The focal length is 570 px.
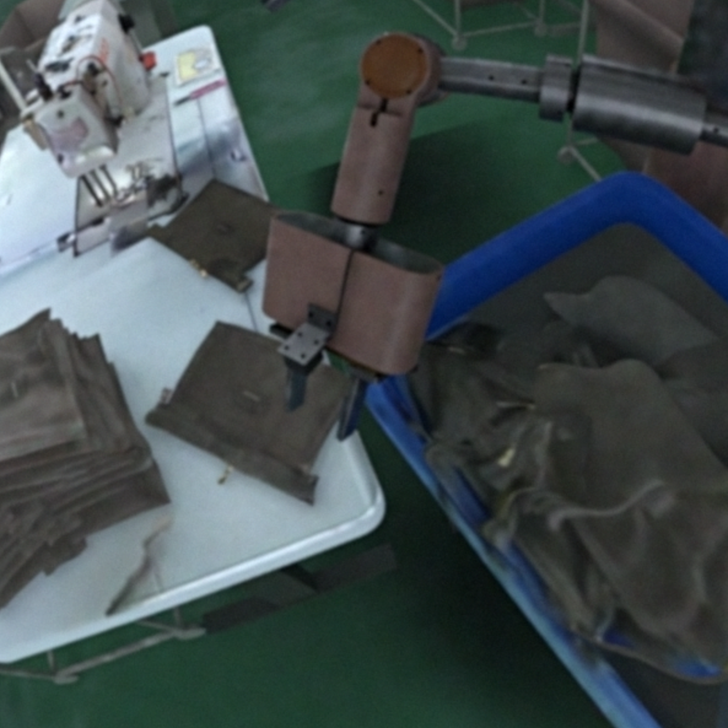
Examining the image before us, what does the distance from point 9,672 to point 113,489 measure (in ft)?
2.953

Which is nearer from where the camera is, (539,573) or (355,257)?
(355,257)

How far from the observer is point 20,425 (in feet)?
1.441

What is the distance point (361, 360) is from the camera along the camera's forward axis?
0.431m

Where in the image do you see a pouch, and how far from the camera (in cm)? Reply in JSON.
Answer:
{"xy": [9, 382], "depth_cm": 48.8}

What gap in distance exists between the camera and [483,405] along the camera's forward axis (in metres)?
0.583

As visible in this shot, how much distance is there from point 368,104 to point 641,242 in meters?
0.484

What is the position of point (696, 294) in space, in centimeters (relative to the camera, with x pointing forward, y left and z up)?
(63.3, -41.7, 9.9)

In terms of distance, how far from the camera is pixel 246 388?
576 mm

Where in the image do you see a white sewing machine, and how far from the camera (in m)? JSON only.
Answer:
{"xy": [87, 123], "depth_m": 0.639}

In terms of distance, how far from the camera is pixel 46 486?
18.27 inches

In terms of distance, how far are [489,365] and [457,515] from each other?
0.181 meters

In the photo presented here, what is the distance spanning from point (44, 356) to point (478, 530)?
0.458 m

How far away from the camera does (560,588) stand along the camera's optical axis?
0.445 meters

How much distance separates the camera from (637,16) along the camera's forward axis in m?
1.083

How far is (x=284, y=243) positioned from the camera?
1.422ft

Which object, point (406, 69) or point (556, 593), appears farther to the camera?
point (556, 593)

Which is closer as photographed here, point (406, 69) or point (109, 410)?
point (406, 69)

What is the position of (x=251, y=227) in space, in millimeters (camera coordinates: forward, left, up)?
(709, 146, 175)
